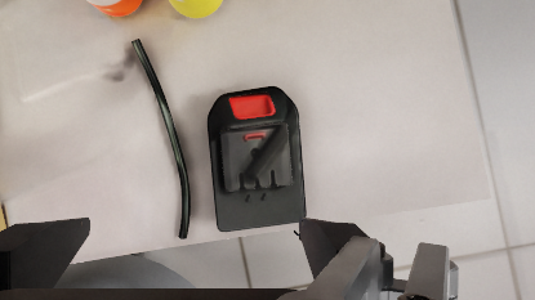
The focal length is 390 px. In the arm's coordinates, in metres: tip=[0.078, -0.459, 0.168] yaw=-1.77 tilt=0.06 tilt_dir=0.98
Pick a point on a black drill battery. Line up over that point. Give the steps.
Black drill battery: pixel (264, 125)
Spot straight below the gripper: (223, 176)
Offset right in the picture ≈ 0.033 m
Offset up in the picture ≈ 0.040 m
Picture right, in the arm's axes = (cos(yaw), sin(yaw)) = (cos(-1.77), sin(-1.77)) = (-0.198, -0.980)
Picture up, in the arm's axes = (-sin(yaw), cos(yaw)) = (0.980, -0.198)
Move = offset right · picture right + offset up · picture up = 0.033 · (-0.198, -0.980) + 0.040 · (0.980, -0.198) = (0.033, -0.040) m
New position = tip + move = (0.078, -0.459) + (0.033, -0.040) = (0.111, -0.499) m
Length of the move = √(0.033² + (-0.040)²) = 0.052 m
Lined up already (within 0.02 m)? 0.052 ≥ 0.02, so no
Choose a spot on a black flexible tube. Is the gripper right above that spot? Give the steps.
Black flexible tube: pixel (160, 94)
Spot straight below the gripper: (223, 176)
Offset right in the picture ≈ -0.056 m
Offset up in the picture ≈ 0.066 m
Picture right, in the arm's axes = (cos(yaw), sin(yaw)) = (cos(-1.77), sin(-1.77)) = (-0.198, -0.980)
Picture up, in the arm's axes = (-sin(yaw), cos(yaw)) = (0.980, -0.198)
Move = offset right · picture right + offset up · picture up = -0.056 · (-0.198, -0.980) + 0.066 · (0.980, -0.198) = (0.076, 0.042) m
New position = tip + move = (0.078, -0.459) + (0.076, 0.042) = (0.154, -0.417) m
Length of the move = √(0.076² + 0.042²) = 0.087 m
Lined up (within 0.02 m)? 0.087 ≥ 0.02, so no
